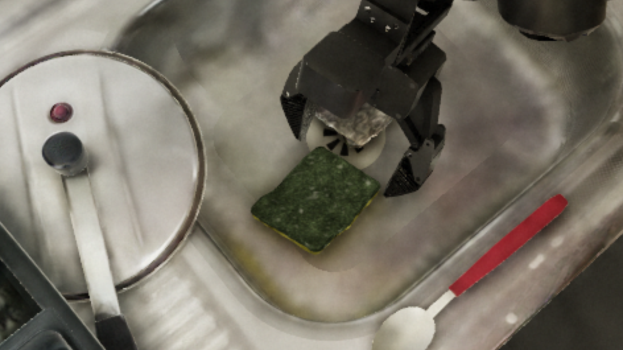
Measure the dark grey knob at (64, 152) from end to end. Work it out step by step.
True size ≈ 3.6 cm
Opposite edges: (48, 136), (82, 170)
Size in the image = √((82 − 48)² + (170 − 136)²) = 48 px
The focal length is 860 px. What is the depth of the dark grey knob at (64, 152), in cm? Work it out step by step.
Depth = focal length × true size ÷ size in the image = 860 × 3.6 ÷ 48 = 64.5 cm
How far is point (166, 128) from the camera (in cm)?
70.2
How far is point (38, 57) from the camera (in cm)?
72.9
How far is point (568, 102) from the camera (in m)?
0.875
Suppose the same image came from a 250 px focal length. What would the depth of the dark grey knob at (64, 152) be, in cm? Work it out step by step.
Depth = focal length × true size ÷ size in the image = 250 × 3.6 ÷ 48 = 18.8 cm
